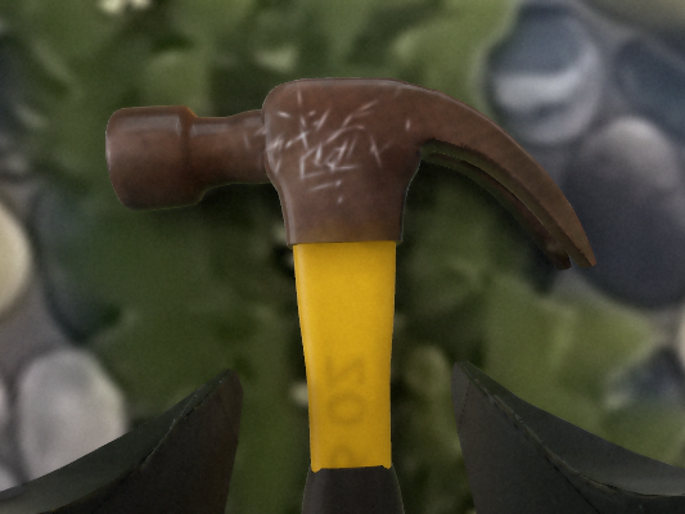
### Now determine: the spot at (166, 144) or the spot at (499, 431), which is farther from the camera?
The spot at (166, 144)

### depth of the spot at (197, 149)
14.8 cm

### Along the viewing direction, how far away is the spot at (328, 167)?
14.6 cm

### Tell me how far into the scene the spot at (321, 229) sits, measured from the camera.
14.6 cm

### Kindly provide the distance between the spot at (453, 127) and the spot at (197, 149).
6.8 cm

